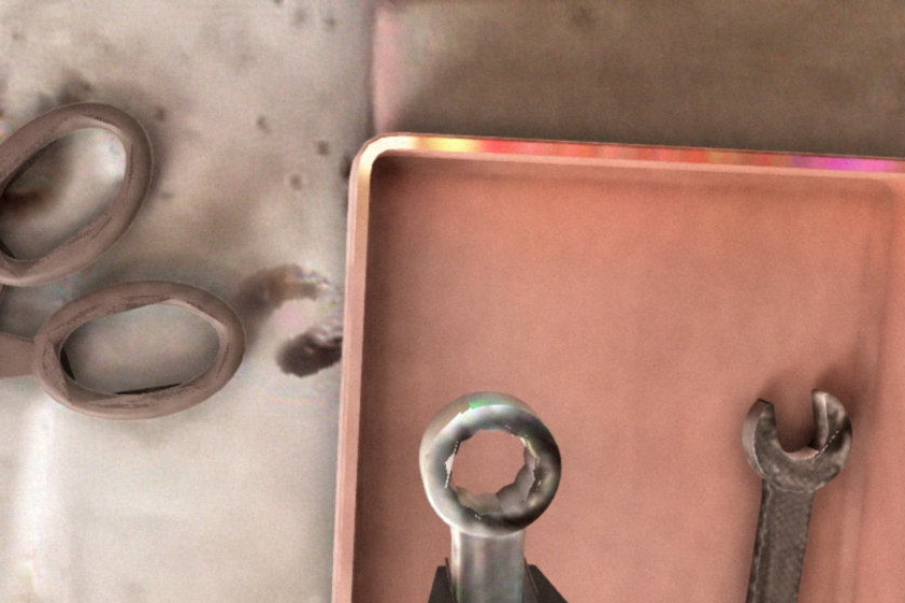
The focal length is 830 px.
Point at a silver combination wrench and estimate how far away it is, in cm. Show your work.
Pixel: (496, 543)
Opposite edges: (432, 505), (548, 505)
Apparent size = 548 - 432 = 116 px
Actual size: about 1.5 cm
Distance = focal length * actual size / apparent size = 830 * 1.5 / 116 = 10.7 cm
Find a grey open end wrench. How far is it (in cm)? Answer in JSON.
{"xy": [792, 472], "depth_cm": 17.2}
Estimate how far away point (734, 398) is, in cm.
17.6
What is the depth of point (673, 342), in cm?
17.3
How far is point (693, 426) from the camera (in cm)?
17.6
